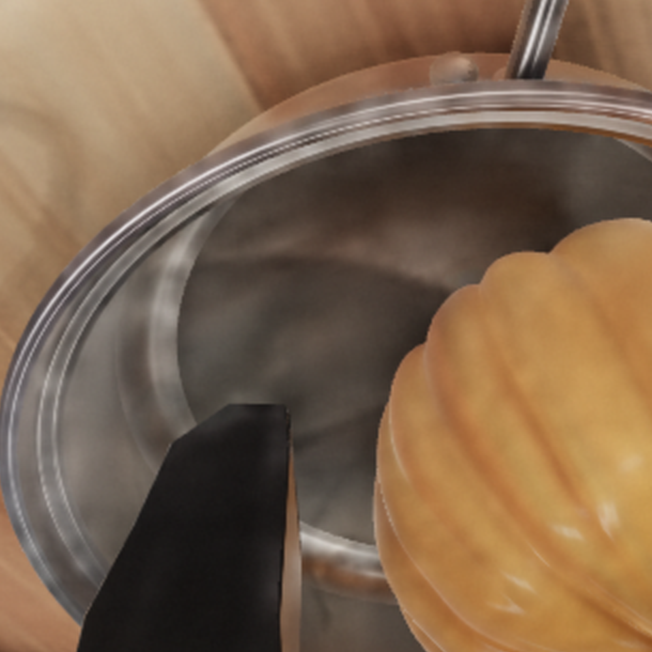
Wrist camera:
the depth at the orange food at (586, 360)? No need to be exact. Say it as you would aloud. Six centimetres.
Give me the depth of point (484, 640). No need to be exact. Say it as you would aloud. Seven centimetres.
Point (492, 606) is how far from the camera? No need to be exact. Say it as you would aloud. Seven centimetres.
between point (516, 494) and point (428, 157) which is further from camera Point (428, 157).
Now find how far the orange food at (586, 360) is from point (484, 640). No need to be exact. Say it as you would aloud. Three centimetres.
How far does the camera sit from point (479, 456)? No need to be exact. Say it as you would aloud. Seven centimetres.
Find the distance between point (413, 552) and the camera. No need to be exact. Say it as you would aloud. Eight centimetres.
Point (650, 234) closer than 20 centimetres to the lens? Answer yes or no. Yes.
